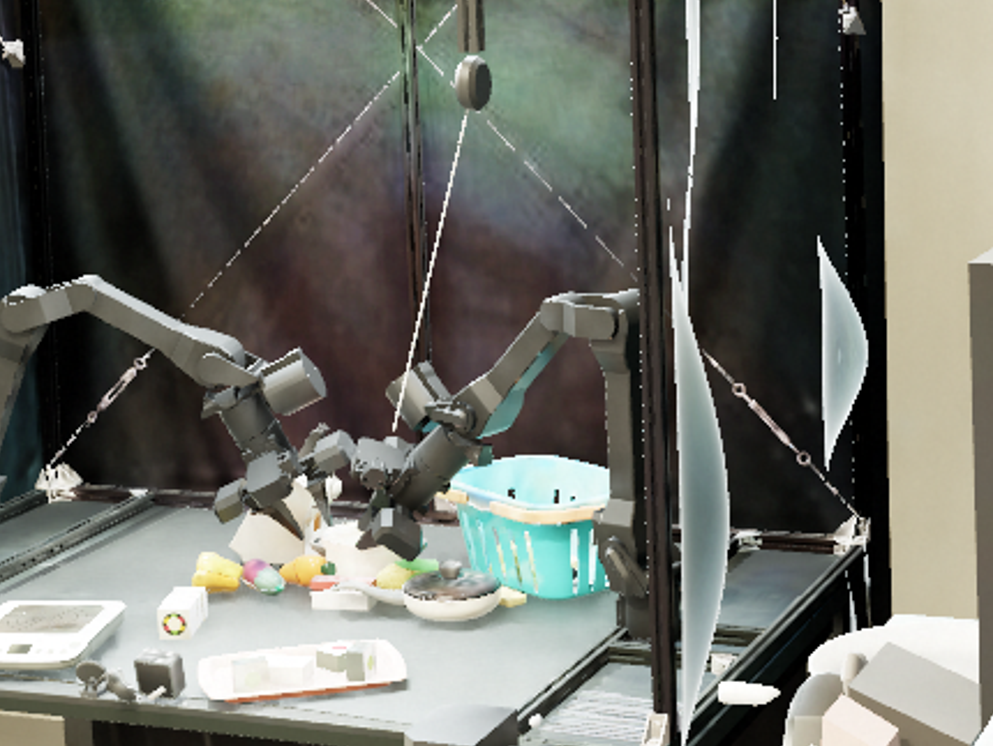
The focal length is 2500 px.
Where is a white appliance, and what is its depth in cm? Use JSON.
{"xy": [54, 645], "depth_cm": 282.9}
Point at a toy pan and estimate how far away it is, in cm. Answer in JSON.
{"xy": [486, 606], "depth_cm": 294.3}
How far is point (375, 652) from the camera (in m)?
2.76
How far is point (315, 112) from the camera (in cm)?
336.4
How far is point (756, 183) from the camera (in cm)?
313.6
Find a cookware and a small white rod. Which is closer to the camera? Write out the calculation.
Cookware: at (428, 587), depth: about 294.8 cm
Small white rod: at (751, 691), depth: about 197.9 cm
Depths: 197.9 < 294.8
Closer to the camera: small white rod
